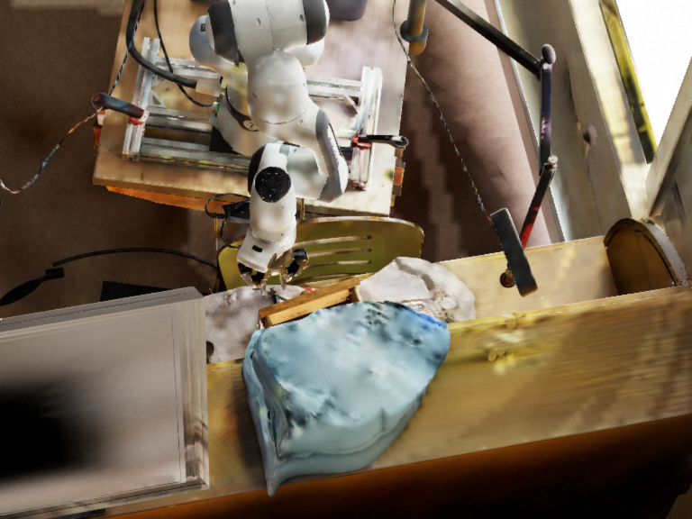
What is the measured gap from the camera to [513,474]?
410.3 centimetres

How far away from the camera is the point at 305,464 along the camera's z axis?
3.883 meters

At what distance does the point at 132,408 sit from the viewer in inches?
134.20

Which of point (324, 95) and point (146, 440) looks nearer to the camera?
point (146, 440)

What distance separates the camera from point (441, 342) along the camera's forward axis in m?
3.970

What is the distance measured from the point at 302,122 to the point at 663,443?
87.9 centimetres

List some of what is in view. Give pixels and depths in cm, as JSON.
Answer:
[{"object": "blue cloth", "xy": [377, 358], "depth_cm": 393.1}]

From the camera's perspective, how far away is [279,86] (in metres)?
3.981

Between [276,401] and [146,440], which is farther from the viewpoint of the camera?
[276,401]

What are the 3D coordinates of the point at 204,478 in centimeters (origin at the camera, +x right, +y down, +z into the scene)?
(-23.2, 36.2, 373.7)

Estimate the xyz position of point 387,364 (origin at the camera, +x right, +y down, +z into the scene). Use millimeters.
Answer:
(73, 182, 3926)

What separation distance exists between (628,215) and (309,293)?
30.75 inches

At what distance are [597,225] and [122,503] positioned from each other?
5.546 feet

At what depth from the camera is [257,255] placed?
4.288m

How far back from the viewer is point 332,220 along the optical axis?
454.6cm

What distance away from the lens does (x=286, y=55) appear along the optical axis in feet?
13.133

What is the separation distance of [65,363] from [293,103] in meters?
0.960

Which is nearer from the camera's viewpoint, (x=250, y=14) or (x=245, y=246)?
(x=250, y=14)
